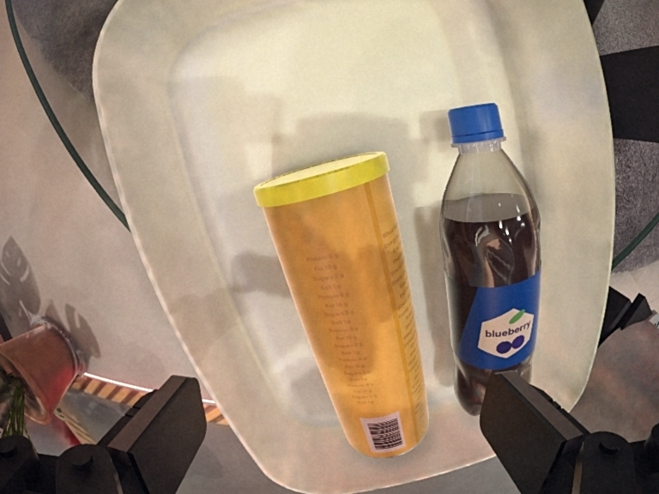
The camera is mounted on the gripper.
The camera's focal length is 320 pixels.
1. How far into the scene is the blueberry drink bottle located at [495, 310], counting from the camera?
The blueberry drink bottle located at [495, 310] sits about 0.163 meters away.
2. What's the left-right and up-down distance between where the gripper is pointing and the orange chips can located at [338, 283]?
Just 0.001 meters left and 0.022 meters up.
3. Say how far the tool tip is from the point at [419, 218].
Around 0.147 meters to the point at [419, 218].
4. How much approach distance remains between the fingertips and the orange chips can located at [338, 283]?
I'd say 0.062 meters.
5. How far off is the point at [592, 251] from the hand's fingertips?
approx 0.179 meters
